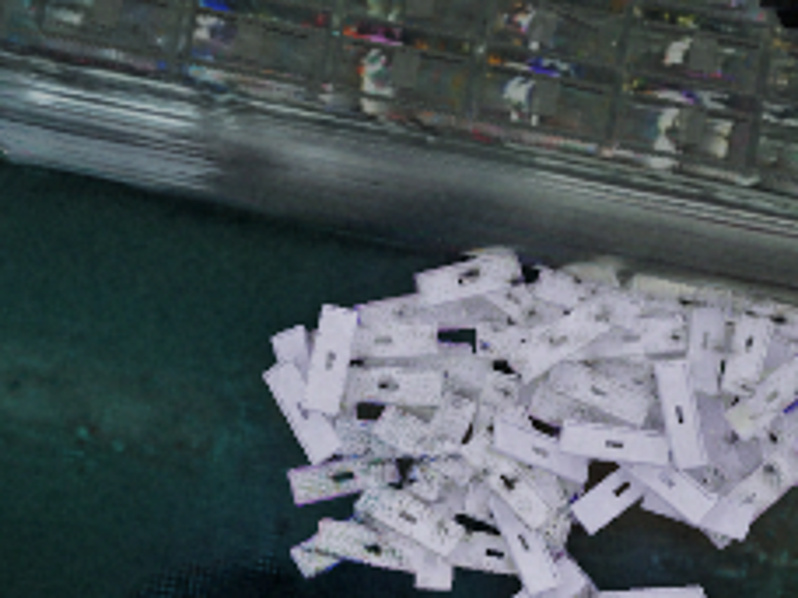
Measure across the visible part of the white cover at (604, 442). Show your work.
Real size ≈ 3.6 cm
Opposite edges: (560, 436), (667, 451)
Size in pixels = √((667 - 560)² + (451 - 436)²) = 108 px
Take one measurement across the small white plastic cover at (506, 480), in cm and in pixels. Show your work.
Real size ≈ 3.6 cm
Opposite edges: (469, 441), (543, 520)
Size in pixels = √((543 - 469)² + (520 - 441)²) = 108 px
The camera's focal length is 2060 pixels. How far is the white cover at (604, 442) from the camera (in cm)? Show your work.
Distance = focal length × real size / size in pixels = 2060 × 3.6 / 108 = 68.7 cm
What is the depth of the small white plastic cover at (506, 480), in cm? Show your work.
Distance = focal length × real size / size in pixels = 2060 × 3.6 / 108 = 68.7 cm
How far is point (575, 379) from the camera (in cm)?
69.0
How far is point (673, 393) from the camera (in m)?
0.68
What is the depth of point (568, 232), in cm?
67.0
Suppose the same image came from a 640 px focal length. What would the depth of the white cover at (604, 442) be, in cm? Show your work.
Distance = focal length × real size / size in pixels = 640 × 3.6 / 108 = 21.3 cm
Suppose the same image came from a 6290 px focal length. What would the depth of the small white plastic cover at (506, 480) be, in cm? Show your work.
Distance = focal length × real size / size in pixels = 6290 × 3.6 / 108 = 209.7 cm
